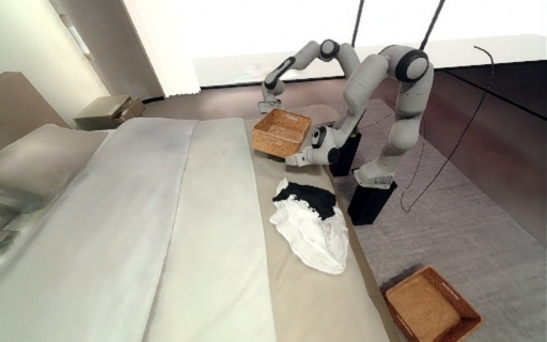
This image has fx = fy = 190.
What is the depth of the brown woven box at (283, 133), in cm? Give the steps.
Real size: about 31.1 cm
Edge pixels: (254, 124), (304, 140)
Size in pixels = sqrt((304 - 254)^2 + (140 - 124)^2) = 52 px
Distance = focal length * real size / size in pixels = 190 * 31.1 / 52 = 113.6 cm
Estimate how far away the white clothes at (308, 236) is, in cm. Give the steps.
Real size: about 40.4 cm
Edge pixels: (281, 200), (338, 274)
Size in pixels = sqrt((338 - 281)^2 + (274 - 200)^2) = 93 px
Distance = focal length * real size / size in pixels = 190 * 40.4 / 93 = 82.5 cm
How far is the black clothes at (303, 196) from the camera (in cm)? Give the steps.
Real size: about 27.9 cm
Edge pixels: (282, 188), (333, 208)
Size in pixels = sqrt((333 - 282)^2 + (208 - 188)^2) = 55 px
Distance = focal length * real size / size in pixels = 190 * 27.9 / 55 = 96.4 cm
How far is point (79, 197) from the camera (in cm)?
101.7
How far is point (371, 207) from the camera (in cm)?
128.8
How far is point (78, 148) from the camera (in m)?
1.370
